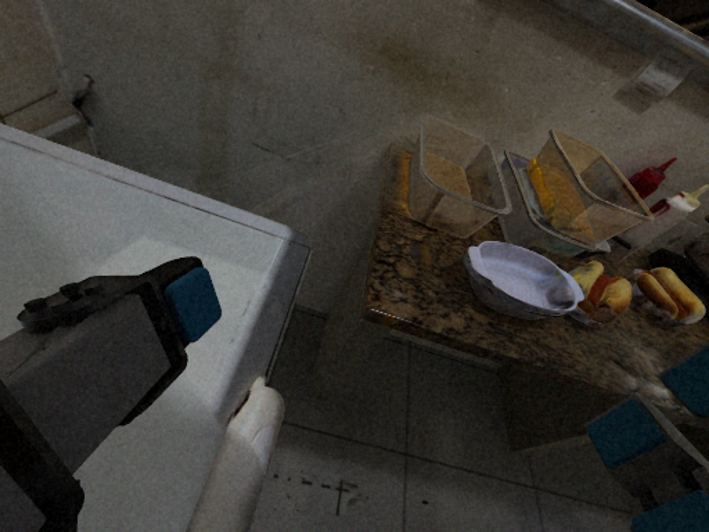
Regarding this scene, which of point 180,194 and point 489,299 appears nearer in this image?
point 180,194

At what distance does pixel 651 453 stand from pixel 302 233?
1.564 feet

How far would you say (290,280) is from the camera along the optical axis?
0.461 meters

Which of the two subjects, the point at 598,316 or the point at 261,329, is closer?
the point at 261,329

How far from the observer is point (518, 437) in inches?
53.78

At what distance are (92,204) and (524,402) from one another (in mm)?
1639

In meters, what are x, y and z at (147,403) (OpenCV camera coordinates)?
(-0.059, 0.040, 0.089)

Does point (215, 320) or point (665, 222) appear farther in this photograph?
point (665, 222)

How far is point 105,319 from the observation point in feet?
0.255

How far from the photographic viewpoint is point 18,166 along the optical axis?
428 millimetres

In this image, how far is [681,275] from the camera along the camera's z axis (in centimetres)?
82.5

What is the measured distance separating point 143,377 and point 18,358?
28 mm

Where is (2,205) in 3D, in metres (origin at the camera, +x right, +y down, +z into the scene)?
(-0.438, -0.075, 0.388)

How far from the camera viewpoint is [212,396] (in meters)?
0.336

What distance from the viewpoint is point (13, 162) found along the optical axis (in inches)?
16.91

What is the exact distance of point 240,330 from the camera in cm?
39.0

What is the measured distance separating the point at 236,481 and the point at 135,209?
381mm

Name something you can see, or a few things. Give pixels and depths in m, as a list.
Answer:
- white oval serving dish [540,279]: 0.626 m
- hot dog [643,283]: 0.724 m
